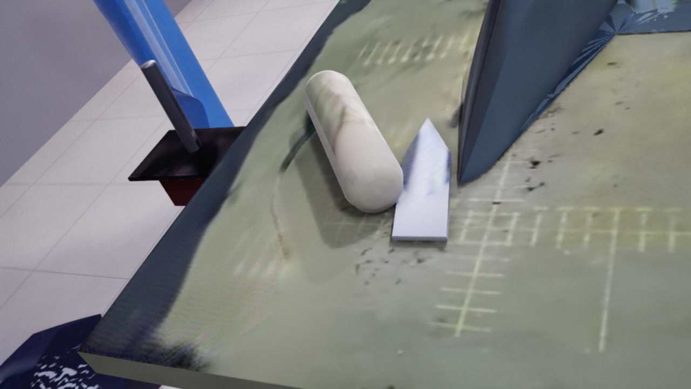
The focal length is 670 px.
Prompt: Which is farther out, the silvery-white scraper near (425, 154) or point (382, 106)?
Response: Point (382, 106)

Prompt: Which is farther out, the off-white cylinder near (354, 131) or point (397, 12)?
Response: Point (397, 12)

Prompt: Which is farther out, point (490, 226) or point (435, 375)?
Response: Point (490, 226)

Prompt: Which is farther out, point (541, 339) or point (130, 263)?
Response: Point (130, 263)

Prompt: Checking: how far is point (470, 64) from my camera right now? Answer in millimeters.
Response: 468 mm

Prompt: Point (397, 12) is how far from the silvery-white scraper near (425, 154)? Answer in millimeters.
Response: 216 mm

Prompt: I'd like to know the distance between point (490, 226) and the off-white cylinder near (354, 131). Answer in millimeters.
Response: 96 mm

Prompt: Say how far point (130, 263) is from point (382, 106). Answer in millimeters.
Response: 1734 mm

